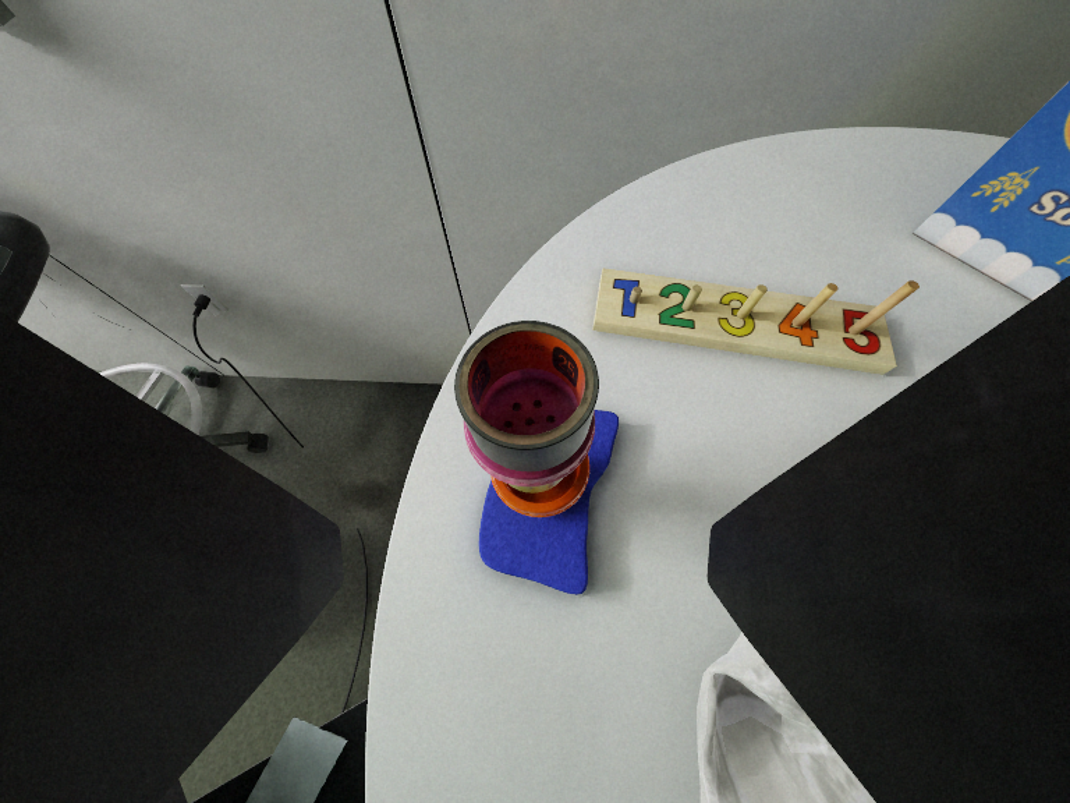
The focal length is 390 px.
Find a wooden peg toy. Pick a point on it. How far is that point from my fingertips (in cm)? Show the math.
Where the fingertips would meet: pixel (525, 552), depth ≈ 7.4 cm
Wooden peg toy: pixel (758, 310), depth ≈ 30.3 cm
Forward = object depth − fingertip depth = 30.3 − 7.4 = 22.9 cm
Right of the fingertips ≈ 17.4 cm
Down from the fingertips ≈ -9.8 cm
Distance = √(forward² + right² + down²) = √(22.9² + 17.4² + (-9.8)²) = 30.4 cm
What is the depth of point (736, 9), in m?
0.507
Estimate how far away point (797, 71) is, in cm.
56.4
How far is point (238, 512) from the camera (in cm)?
4.9
